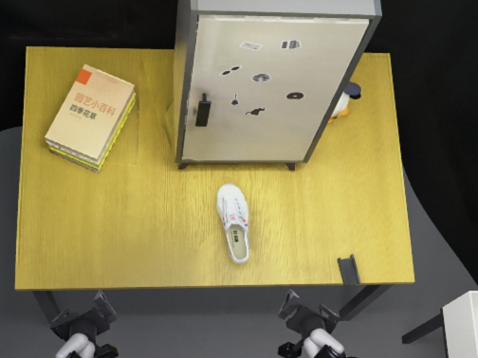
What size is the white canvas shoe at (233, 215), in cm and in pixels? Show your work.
True size ≈ 25.5 cm
Endpoints: (226, 183), (245, 261)
Apparent size = √((245 - 226)² + (261 - 183)²) = 80 px
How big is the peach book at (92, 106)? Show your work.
True size ≈ 26.9 cm
Endpoints: (70, 152), (109, 74)
Apparent size = √((109 - 70)² + (152 - 74)²) = 87 px
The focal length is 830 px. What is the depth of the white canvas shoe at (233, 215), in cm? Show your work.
Distance = focal length · true size / apparent size = 830 · 25.5 / 80 = 264.6 cm
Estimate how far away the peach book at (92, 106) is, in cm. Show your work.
Distance = focal length · true size / apparent size = 830 · 26.9 / 87 = 256.6 cm
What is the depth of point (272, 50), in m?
1.85
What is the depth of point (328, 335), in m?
1.83
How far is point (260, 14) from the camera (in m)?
1.71
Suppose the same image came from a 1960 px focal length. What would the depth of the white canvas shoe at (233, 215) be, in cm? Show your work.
Distance = focal length · true size / apparent size = 1960 · 25.5 / 80 = 624.8 cm
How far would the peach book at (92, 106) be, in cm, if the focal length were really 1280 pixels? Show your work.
Distance = focal length · true size / apparent size = 1280 · 26.9 / 87 = 395.8 cm
